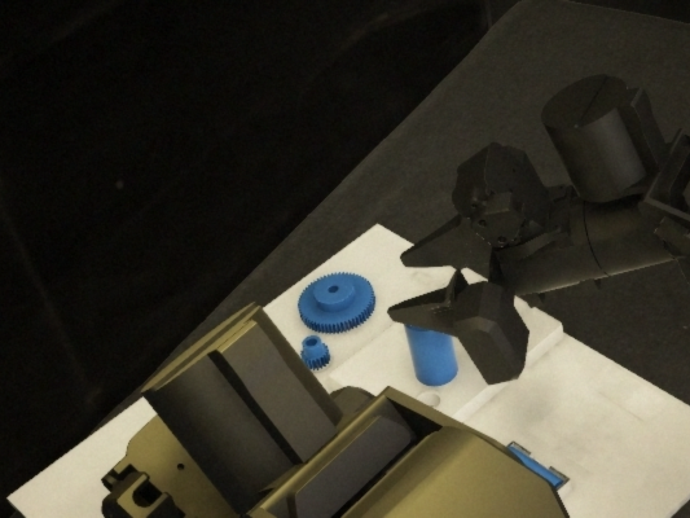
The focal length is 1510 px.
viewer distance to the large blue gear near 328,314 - 47.4 inches.
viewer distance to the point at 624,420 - 42.5 inches.
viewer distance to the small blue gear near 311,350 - 45.9 inches.
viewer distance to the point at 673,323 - 45.2 inches.
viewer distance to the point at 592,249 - 39.1 inches.
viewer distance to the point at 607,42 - 56.5 inches.
